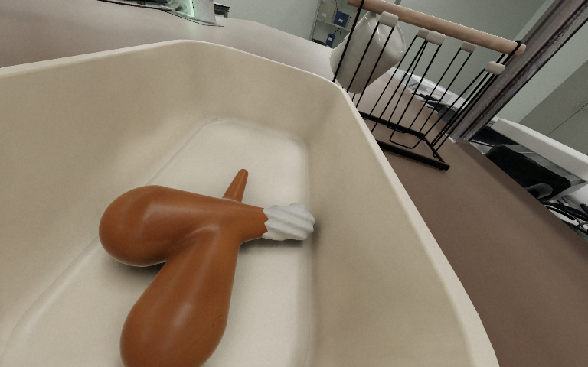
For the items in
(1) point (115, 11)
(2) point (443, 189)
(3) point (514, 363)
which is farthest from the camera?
(1) point (115, 11)

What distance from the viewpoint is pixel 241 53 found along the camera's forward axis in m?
0.148

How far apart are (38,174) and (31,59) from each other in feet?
1.138

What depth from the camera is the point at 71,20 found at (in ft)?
1.278

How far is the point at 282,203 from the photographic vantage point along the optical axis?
0.120 meters

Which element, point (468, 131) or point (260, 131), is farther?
point (468, 131)

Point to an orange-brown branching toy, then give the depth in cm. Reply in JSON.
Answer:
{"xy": [140, 235], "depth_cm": 5.9}

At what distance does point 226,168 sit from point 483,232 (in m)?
0.288

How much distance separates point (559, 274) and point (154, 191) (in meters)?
0.364

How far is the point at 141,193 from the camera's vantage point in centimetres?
6.4

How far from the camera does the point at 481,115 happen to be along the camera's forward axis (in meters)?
0.419

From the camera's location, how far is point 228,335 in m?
0.067

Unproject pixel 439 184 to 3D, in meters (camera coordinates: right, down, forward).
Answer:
(0.215, 0.002, 0.278)

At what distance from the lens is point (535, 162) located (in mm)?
356

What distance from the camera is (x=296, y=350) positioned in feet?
0.226

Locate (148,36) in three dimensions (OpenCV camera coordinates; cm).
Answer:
(-34.8, -35.1, 44.9)

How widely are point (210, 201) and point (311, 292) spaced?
5.8 centimetres

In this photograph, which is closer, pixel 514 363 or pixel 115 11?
pixel 514 363

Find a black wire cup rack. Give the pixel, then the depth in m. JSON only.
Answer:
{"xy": [396, 136], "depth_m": 0.374}
